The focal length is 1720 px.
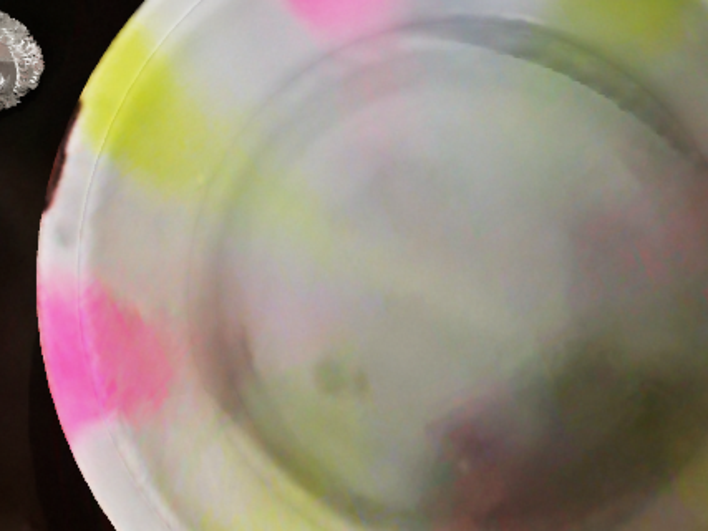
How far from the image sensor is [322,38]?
28.37 inches

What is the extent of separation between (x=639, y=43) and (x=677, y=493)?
0.596 feet

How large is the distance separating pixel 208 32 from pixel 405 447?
0.191 meters

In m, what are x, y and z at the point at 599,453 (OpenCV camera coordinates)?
(0.102, 0.078, 0.715)

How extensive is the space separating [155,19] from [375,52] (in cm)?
11.6

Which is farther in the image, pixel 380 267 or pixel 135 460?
pixel 380 267

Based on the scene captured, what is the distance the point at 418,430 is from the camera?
28.43 inches

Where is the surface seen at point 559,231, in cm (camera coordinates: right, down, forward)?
(8.7, -1.4, 72.5)

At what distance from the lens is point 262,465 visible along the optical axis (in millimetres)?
721

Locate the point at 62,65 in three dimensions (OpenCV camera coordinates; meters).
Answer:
(-0.130, -0.089, 0.764)

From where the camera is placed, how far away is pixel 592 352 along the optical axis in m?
0.719

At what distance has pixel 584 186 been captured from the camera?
72.6 cm

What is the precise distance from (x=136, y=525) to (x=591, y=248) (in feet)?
0.736

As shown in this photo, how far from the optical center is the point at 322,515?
28.25 inches

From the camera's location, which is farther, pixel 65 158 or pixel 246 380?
pixel 246 380

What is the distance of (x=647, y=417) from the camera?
2.346ft

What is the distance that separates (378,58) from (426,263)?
90mm

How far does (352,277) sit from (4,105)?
173 millimetres

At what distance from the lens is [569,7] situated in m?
0.703

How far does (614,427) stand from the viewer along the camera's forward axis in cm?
71.6
